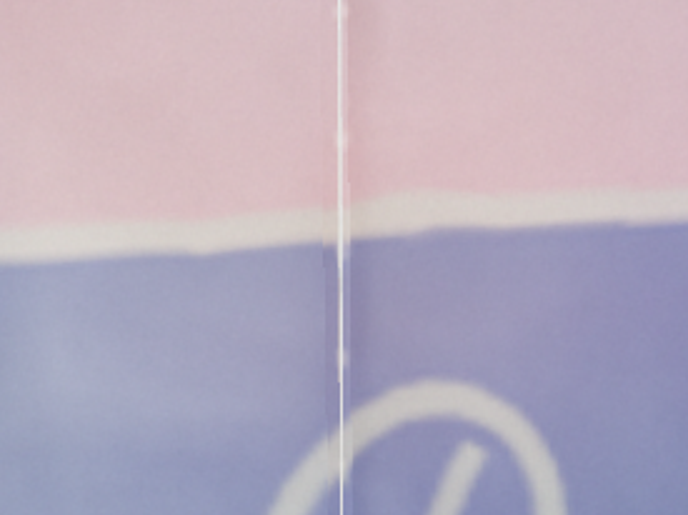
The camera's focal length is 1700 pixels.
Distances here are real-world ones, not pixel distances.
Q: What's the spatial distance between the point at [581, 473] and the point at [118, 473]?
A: 0.033 m.
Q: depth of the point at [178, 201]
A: 0.117 m.
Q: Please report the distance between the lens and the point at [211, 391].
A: 0.121 m.
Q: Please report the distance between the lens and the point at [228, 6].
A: 0.113 m.
